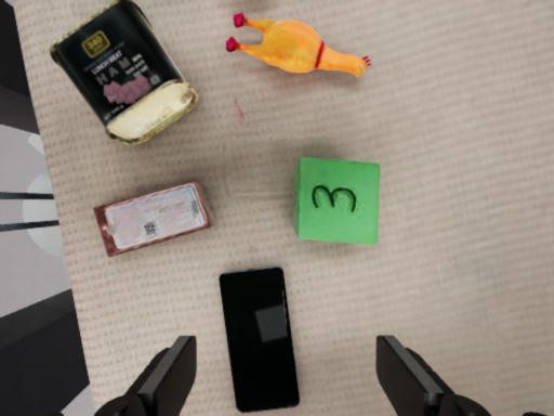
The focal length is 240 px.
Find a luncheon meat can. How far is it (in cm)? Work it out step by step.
Position in the image: (115, 67)
Edges: (85, 101), (162, 46)
Size in the image = sqrt((162 - 85)**2 + (101 - 46)**2) = 95 px
Actual size ~ 8.8 cm
Distance from the camera = focal length * actual size / size in the image = 240 * 8.8 / 95 = 22.2 cm
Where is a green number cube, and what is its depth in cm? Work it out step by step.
Position in the image: (318, 210)
Edges: (294, 198), (378, 203)
Size in the image = sqrt((378 - 294)**2 + (203 - 198)**2) = 84 px
Actual size ~ 7.4 cm
Distance from the camera = focal length * actual size / size in the image = 240 * 7.4 / 84 = 21.1 cm
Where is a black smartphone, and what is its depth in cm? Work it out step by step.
Position in the image: (269, 389)
Edges: (250, 268), (269, 410)
Size in the image = sqrt((269 - 250)**2 + (410 - 268)**2) = 143 px
Actual size ~ 16.4 cm
Distance from the camera = focal length * actual size / size in the image = 240 * 16.4 / 143 = 27.5 cm
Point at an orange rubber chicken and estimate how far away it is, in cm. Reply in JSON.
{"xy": [305, 50], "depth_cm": 23.8}
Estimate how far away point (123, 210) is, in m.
0.26
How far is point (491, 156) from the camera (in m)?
0.28
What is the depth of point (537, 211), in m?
0.28
